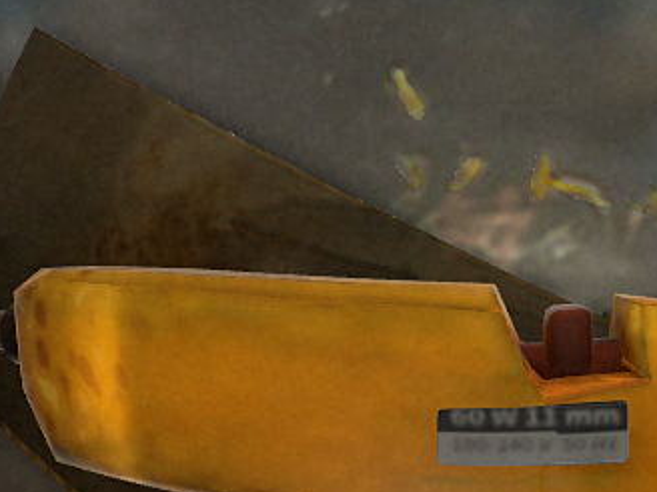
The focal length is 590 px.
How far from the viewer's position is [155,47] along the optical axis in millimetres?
251

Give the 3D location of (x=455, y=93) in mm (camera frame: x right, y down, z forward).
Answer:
(46, -57, 209)

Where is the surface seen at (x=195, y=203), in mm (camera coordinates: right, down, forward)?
(-52, -16, 226)

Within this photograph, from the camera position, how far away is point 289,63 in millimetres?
230

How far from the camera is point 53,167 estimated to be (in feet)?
0.832

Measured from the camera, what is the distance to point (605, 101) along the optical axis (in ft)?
0.633

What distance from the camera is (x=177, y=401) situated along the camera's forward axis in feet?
0.327

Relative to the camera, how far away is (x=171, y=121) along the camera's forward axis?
236 mm

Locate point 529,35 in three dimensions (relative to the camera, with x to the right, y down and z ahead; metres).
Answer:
(0.073, -0.080, 0.204)

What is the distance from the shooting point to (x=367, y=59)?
0.221 m

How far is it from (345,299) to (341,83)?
0.479 ft

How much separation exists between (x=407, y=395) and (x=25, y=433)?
0.737 feet

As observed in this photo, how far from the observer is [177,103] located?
24.3 cm

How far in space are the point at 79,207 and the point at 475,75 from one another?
175mm

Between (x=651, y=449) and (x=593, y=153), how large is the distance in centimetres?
14.0

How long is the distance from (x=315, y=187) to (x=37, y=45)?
174 millimetres

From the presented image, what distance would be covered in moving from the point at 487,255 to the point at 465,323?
11.7 cm

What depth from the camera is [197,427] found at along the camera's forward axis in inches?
3.88
